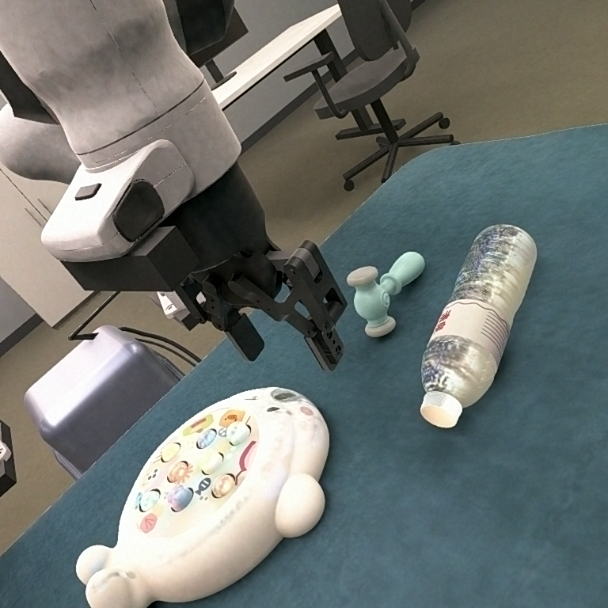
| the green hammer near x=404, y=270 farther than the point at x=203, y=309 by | 18.7cm |
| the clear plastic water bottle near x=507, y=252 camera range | 52.0cm |
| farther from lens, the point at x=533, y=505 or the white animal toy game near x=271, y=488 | the white animal toy game near x=271, y=488 |
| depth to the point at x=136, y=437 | 72.7cm |
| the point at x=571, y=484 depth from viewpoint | 38.0cm |
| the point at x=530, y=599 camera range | 33.9cm |
